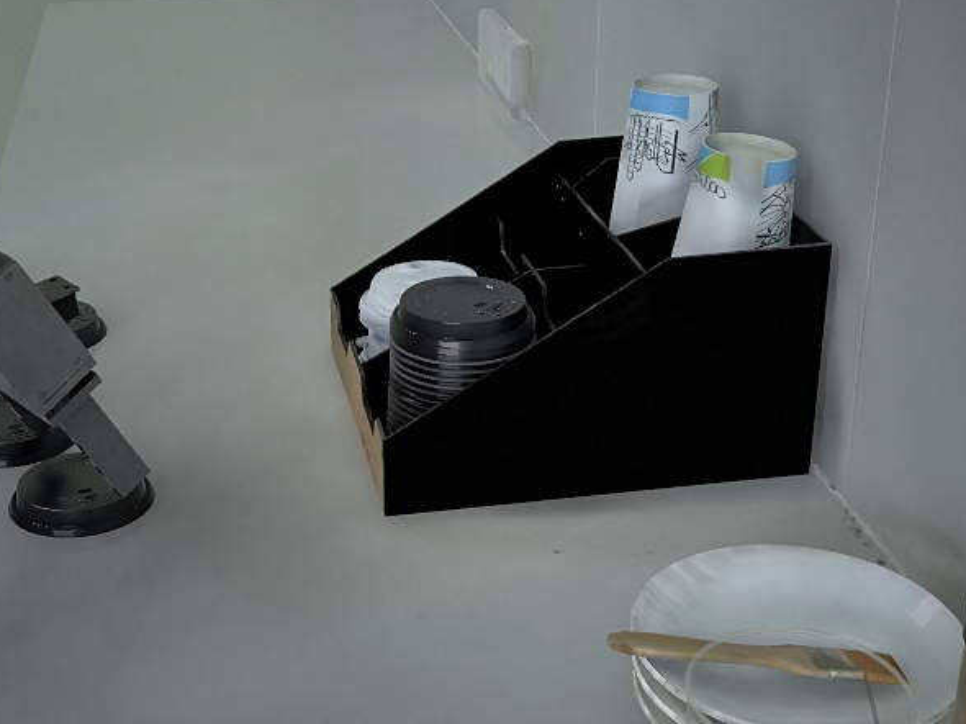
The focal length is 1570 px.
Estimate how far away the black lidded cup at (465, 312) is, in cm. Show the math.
True size ≈ 8.7 cm
Edges: (393, 312), (533, 312)
Size in pixels = 533 - 393 = 140 px
Depth = focal length * true size / size in pixels = 1570 * 8.7 / 140 = 97.6 cm
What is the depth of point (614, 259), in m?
1.021
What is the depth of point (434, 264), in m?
1.141
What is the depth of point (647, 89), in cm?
107.1
